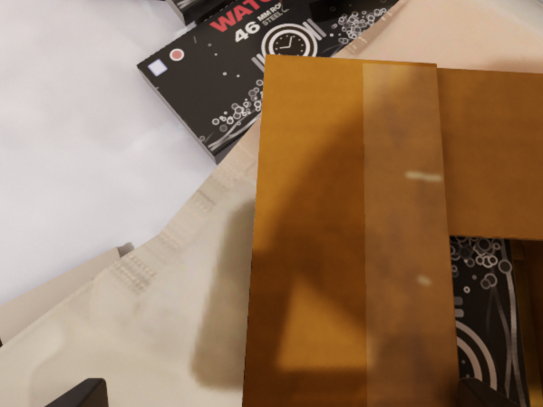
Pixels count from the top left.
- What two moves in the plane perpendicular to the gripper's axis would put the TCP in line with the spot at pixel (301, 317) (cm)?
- The in-plane displacement from the gripper axis to the spot at pixel (301, 317) amounts to 0.5 centimeters to the right and 1.4 centimeters up.
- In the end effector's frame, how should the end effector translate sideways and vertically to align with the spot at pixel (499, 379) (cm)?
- Move 7.5 centimeters to the right and 2.2 centimeters down.
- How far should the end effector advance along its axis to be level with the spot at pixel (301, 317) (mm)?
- 12 millimeters or so.
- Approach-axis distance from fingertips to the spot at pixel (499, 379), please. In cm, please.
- Still 3.4 centimeters.
